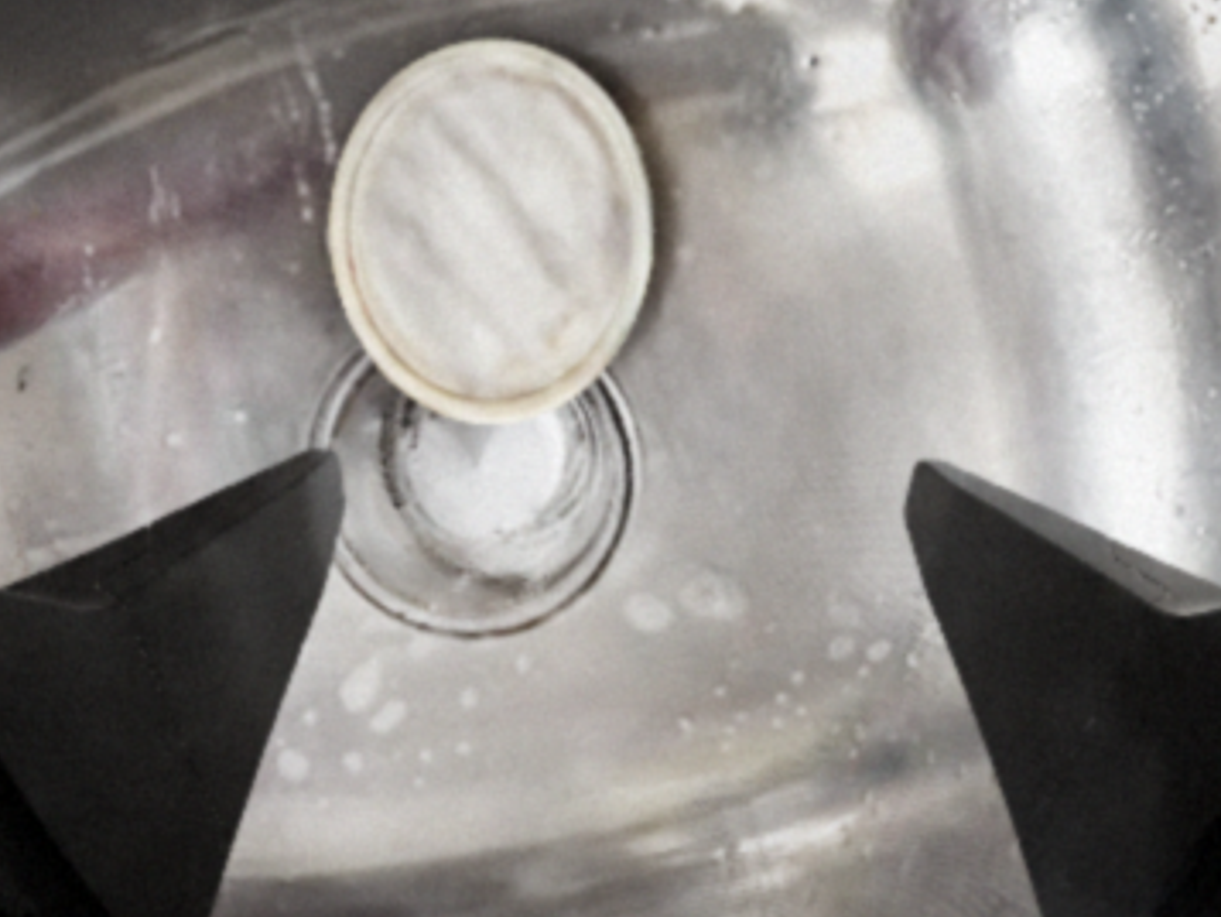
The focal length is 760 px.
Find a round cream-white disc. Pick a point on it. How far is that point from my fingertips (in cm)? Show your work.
Where the fingertips would meet: at (631, 489), depth ≈ 11.0 cm
Round cream-white disc: at (524, 306), depth ≈ 19.5 cm
Ahead = object depth - fingertip depth = 19.5 - 11.0 = 8.5 cm
Right of the fingertips ≈ -2.1 cm
Down from the fingertips ≈ -4.2 cm
Distance = sqrt(ahead^2 + right^2 + down^2) = sqrt(8.5^2 + (-2.1)^2 + (-4.2)^2) = 9.7 cm
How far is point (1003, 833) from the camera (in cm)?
17.8
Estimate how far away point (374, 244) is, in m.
0.191
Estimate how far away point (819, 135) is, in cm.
19.9
